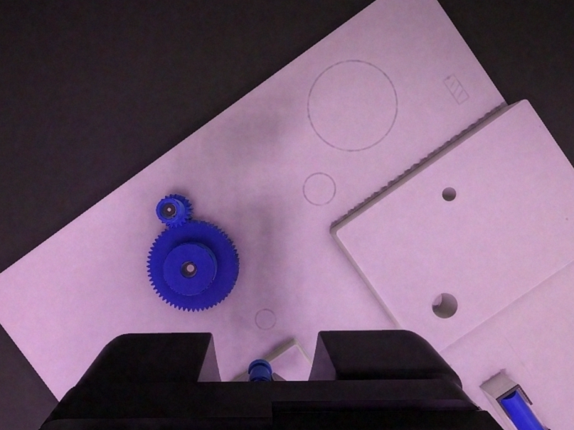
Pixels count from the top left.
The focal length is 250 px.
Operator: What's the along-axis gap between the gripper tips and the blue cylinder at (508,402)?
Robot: 1.3 centimeters
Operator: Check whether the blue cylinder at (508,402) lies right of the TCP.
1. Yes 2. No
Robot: 1
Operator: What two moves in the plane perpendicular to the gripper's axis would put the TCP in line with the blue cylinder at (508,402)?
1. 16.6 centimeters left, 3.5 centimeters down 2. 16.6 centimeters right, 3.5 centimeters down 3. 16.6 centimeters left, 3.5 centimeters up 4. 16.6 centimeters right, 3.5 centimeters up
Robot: 2
